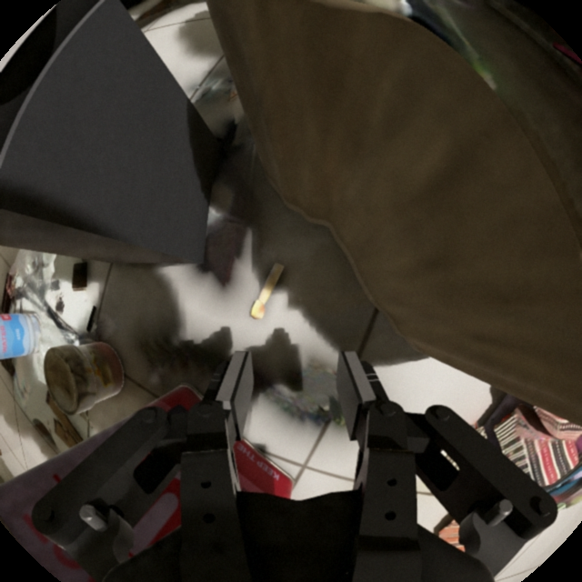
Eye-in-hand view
What's the camera depth reading for the glue spreader at x=263, y=297? Answer in a sentence. -> It's 23.0 cm away.
distance the dark brown block at x=78, y=273 and the surface at x=327, y=456
Tell me briefly. -> Around 38.9 cm, point to point.
Which of the dirty jar at x=102, y=367 or the dark brown block at x=78, y=273 is the shorter distance from the camera? Answer in a sentence. -> The dirty jar is closer to the camera.
